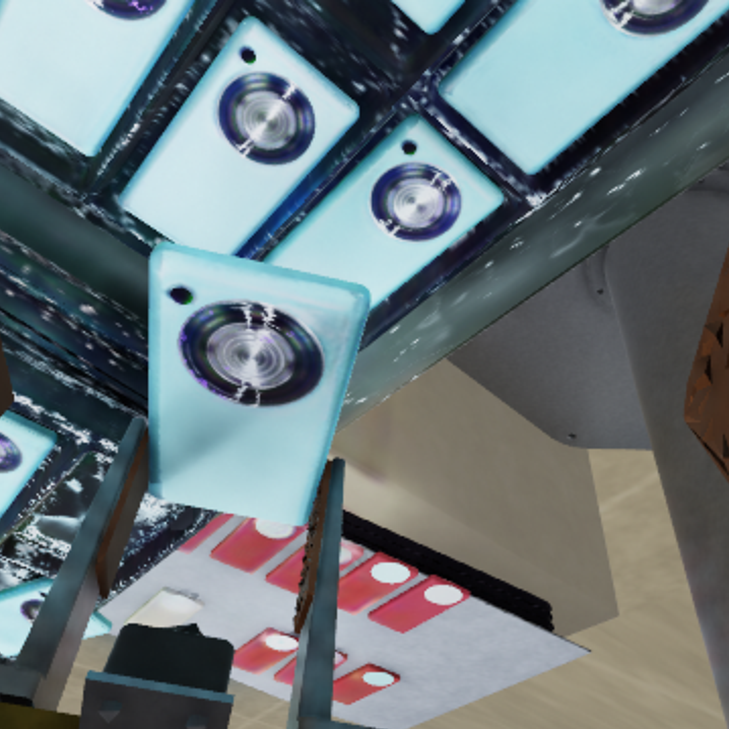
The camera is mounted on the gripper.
Counting only the direction the gripper points, the light cyan smartphone located at 232,392 is ahead of the jaw tips by 9.7 centimeters.
Depth aside, aligning with the light cyan smartphone located at 232,392 needs a move of 3.5 centimeters to the left and 6.8 centimeters down.
The lateral correction needed for the light blue smartphone located at 240,110 is to the left.
To line up with the spot at 303,248, the gripper must shift left.
Depth-wise, along the approach, the light blue smartphone located at 240,110 lies in front of the fingers by 22.0 centimeters.
Moving straight along its axis, the tool tip reaches the level of the spot at 303,248 after 23.6 centimeters.
